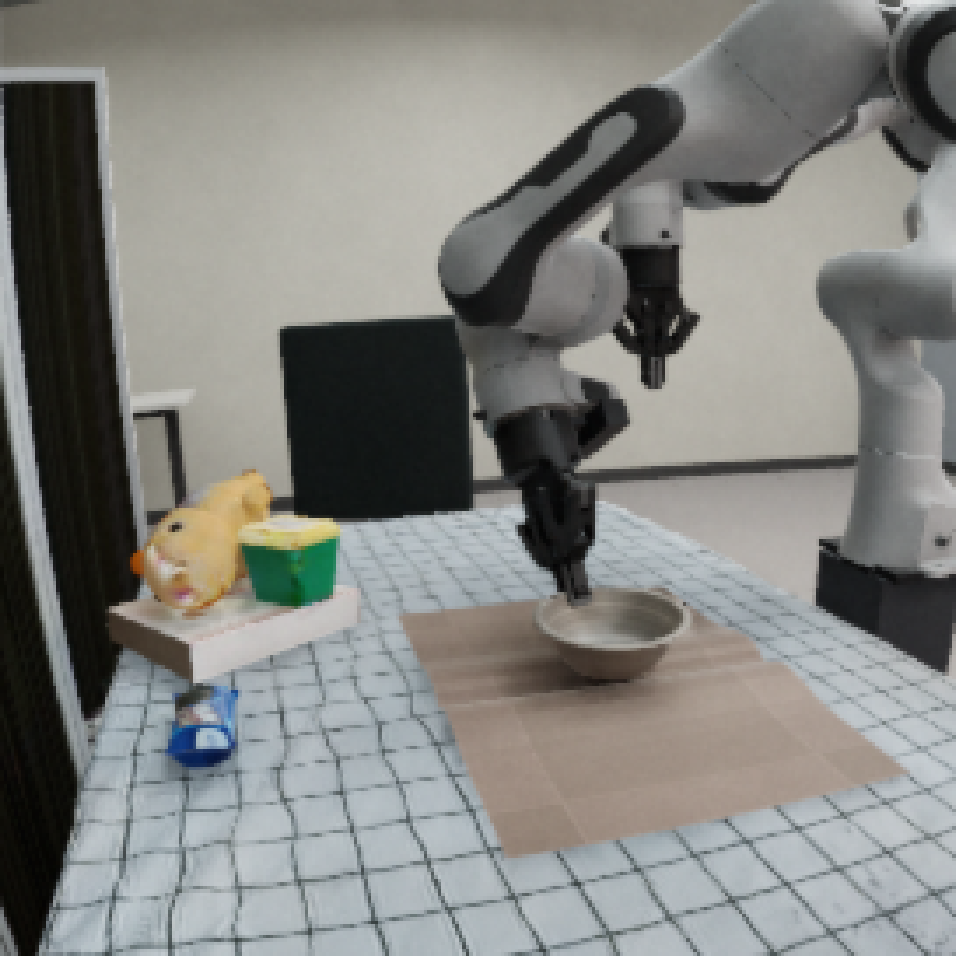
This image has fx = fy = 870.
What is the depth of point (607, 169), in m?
0.561
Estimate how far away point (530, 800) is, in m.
0.553
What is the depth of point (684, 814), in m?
0.517
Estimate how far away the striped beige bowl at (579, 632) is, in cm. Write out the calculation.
Actual span: about 11.5 cm
Edges: (542, 632), (686, 632)
Span in the image = 686 - 542 = 144 px
Depth = focal length * actual span / span in the image = 870 * 11.5 / 144 = 69.5 cm
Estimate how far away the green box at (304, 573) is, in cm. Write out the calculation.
Actual span: about 8.6 cm
Edges: (249, 577), (335, 571)
Span in the image = sqrt((335 - 249)^2 + (577 - 571)^2) = 86 px
Depth = focal length * actual span / span in the image = 870 * 8.6 / 86 = 87.0 cm
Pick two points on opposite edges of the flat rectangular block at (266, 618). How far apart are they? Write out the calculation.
Actual span: about 23.7 cm
Edges: (130, 648), (360, 599)
Span in the image = sqrt((360 - 130)^2 + (648 - 599)^2) = 235 px
